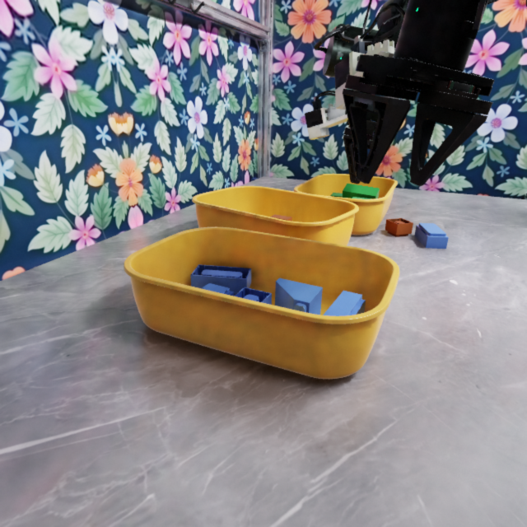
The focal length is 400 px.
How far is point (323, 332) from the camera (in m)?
0.287
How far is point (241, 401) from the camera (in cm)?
29.5
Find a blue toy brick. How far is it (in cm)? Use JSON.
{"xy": [431, 238], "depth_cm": 61.6}
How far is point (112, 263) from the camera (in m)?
0.541
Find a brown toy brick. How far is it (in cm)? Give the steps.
Pixel: (403, 225)
Endpoints: (385, 227), (412, 227)
Size in the image = 412 − 385 = 27 px
Actual size ≈ 4.4 cm
Distance = focal length × actual size ÷ size in the image = 400 × 4.4 ÷ 27 = 65.2 cm
